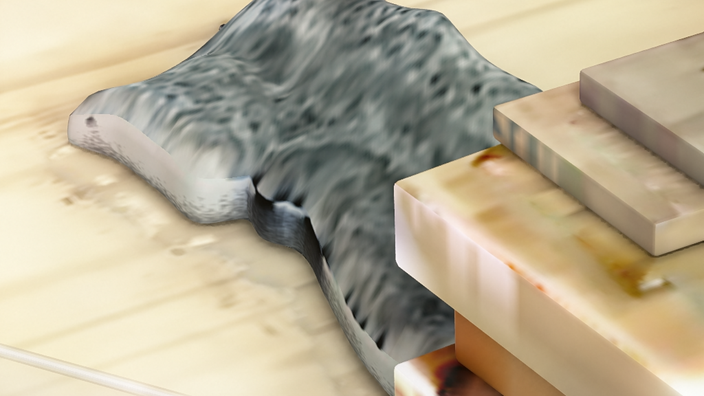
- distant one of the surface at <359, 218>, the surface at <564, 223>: the surface at <359, 218>
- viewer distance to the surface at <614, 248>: 46cm
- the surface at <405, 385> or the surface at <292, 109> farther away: the surface at <292, 109>
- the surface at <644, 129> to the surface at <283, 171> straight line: 14cm
